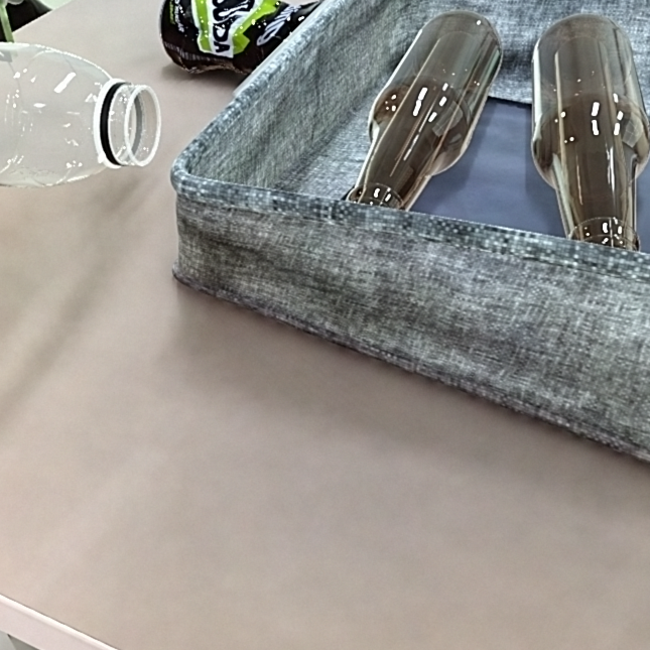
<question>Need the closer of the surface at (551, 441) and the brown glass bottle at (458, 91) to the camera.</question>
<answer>The surface at (551, 441).</answer>
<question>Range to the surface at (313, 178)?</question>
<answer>39.4 cm.</answer>
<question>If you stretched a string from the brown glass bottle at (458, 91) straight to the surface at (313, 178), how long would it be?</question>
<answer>8.4 cm.</answer>
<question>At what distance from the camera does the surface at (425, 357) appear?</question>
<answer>28.8 cm.</answer>
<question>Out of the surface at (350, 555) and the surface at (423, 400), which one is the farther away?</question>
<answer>The surface at (423, 400).</answer>
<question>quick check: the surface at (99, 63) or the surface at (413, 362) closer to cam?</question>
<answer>The surface at (413, 362).</answer>
